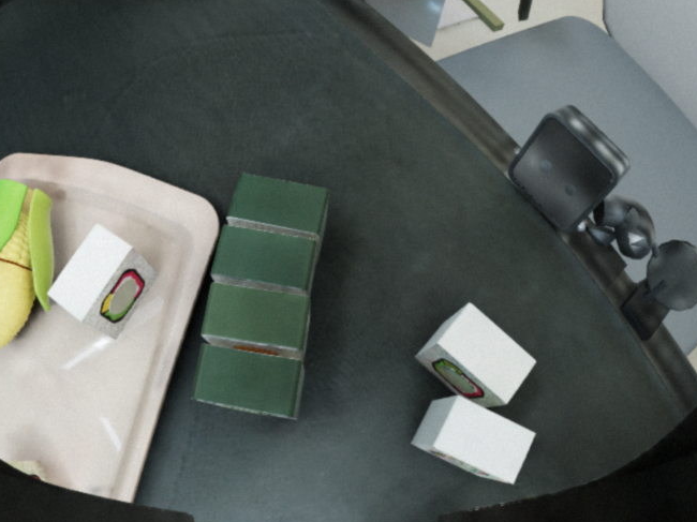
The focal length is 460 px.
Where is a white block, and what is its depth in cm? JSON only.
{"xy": [493, 434], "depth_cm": 14.9}
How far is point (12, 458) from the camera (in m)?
0.169
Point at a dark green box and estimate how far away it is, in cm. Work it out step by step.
Location: (248, 383)
Edge pixels: (196, 372), (302, 390)
Apparent size = √((302 − 196)² + (390 − 372)²) = 108 px
Real size ≈ 3.9 cm
Distance = focal length × real size ÷ apparent size = 460 × 3.9 ÷ 108 = 16.6 cm
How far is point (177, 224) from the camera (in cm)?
20.7
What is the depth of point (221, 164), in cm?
23.2
